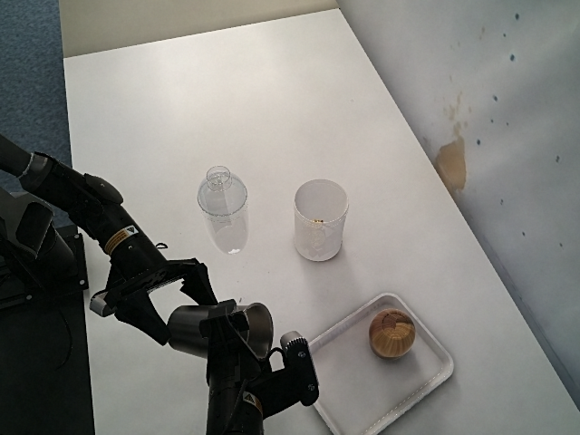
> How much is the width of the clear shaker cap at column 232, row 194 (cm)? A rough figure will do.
Roughly 8 centimeters.
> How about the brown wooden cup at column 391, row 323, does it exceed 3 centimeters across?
Yes.
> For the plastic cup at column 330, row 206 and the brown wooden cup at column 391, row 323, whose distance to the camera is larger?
The plastic cup.
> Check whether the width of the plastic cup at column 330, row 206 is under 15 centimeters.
Yes.
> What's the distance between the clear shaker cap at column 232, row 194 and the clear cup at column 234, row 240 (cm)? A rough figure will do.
Roughly 12 centimeters.
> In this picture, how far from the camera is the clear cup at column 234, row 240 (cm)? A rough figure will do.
Roughly 91 centimeters.
